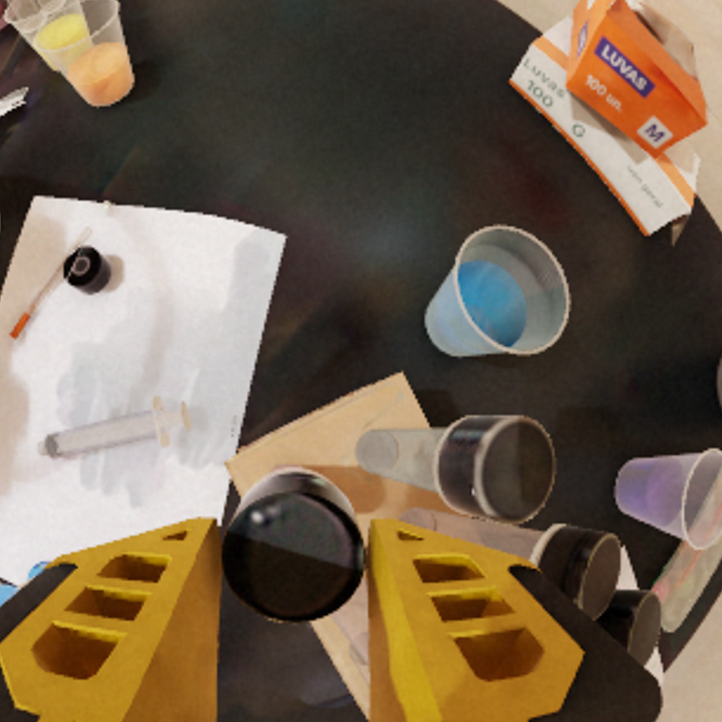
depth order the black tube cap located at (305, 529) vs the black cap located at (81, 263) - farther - the black cap
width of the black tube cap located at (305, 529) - 0.029 m
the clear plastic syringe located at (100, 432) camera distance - 0.254 m
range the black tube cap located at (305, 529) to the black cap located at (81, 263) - 0.259 m
